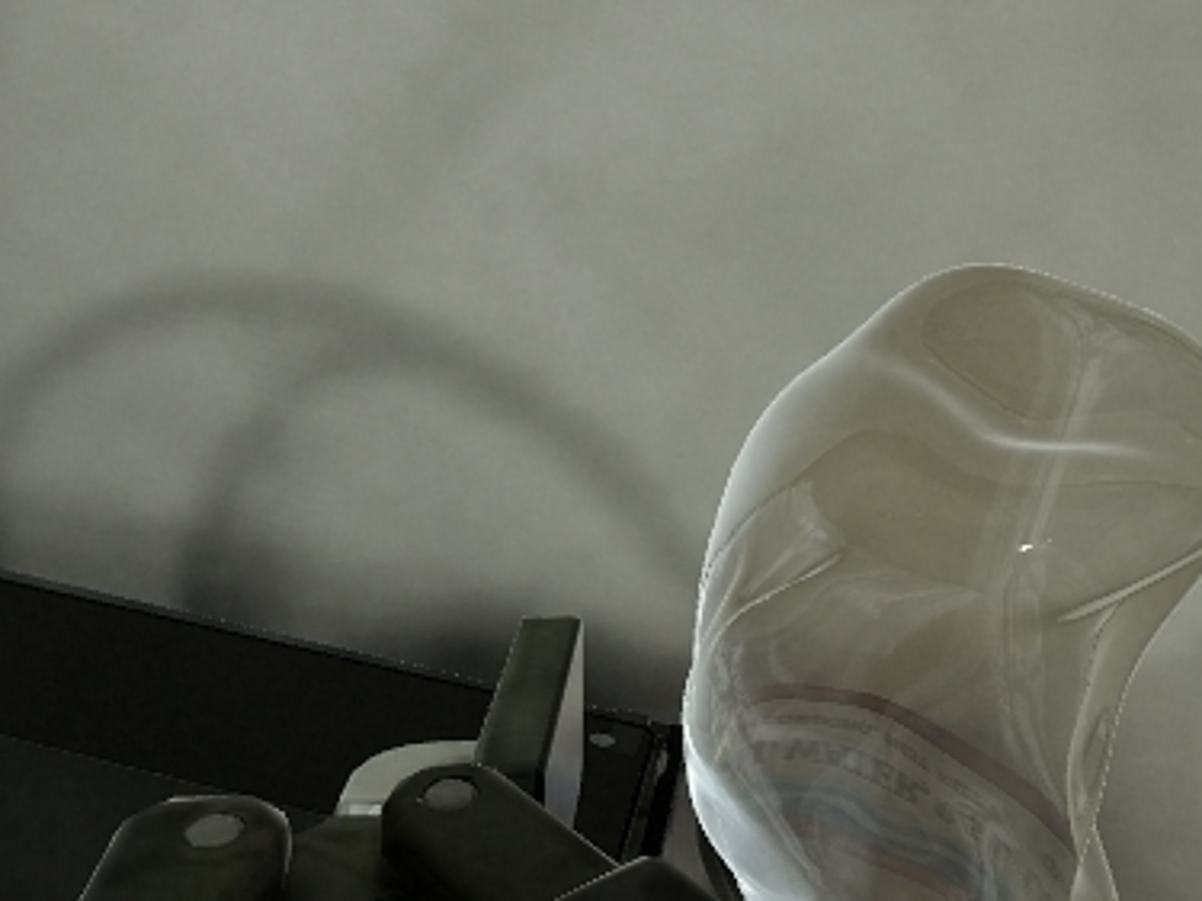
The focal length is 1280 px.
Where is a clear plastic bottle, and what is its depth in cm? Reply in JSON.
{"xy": [883, 505], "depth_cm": 14.2}
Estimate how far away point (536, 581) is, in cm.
23.2
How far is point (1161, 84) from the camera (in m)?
0.164
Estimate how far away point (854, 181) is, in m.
0.179
